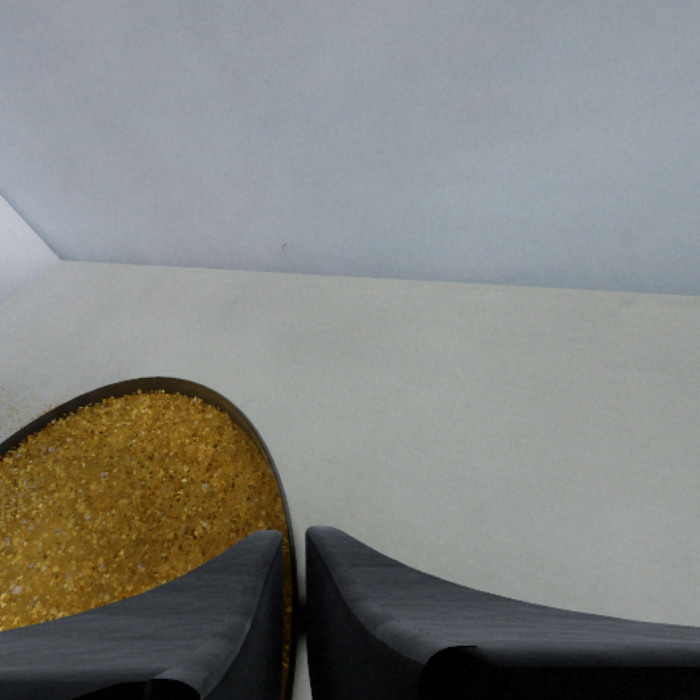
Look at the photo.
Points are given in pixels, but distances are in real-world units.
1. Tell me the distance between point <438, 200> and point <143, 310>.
I get 37.2cm.
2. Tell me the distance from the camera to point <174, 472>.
I'd estimate 9.9cm.
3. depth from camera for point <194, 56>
About 26.0cm from the camera.
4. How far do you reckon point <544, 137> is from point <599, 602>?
Around 24.6cm, point to point.
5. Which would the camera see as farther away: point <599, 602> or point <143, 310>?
Point <143, 310> is the more distant one.
